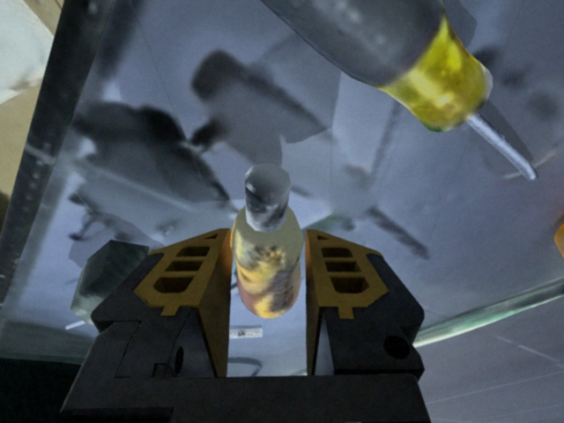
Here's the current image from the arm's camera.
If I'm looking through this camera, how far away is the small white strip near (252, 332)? 32.6 centimeters
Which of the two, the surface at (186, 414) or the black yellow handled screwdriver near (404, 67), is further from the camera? the black yellow handled screwdriver near (404, 67)
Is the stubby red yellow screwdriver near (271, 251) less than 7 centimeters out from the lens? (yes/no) no
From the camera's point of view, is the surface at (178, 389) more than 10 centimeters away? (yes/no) no
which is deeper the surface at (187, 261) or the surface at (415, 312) the surface at (187, 261)
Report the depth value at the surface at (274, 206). 9.6 centimeters
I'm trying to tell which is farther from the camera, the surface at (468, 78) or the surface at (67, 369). the surface at (67, 369)
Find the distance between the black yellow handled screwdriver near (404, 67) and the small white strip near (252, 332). 28.9 centimeters
